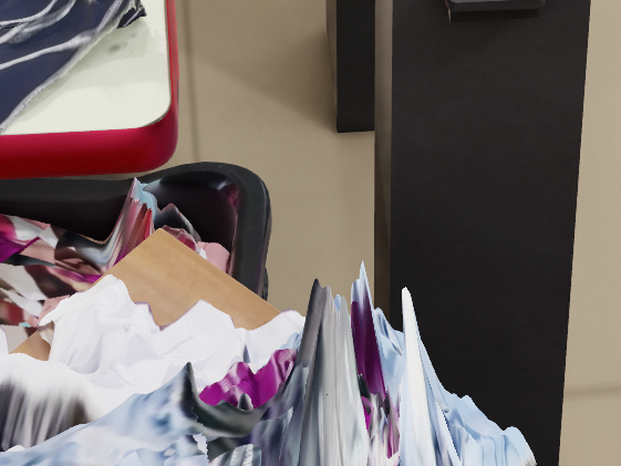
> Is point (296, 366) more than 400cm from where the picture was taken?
no
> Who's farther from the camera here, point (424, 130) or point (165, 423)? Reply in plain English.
Point (424, 130) is deeper.
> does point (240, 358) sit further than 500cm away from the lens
no
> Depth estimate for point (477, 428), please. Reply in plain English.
Estimated at 239cm.
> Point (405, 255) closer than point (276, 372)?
no
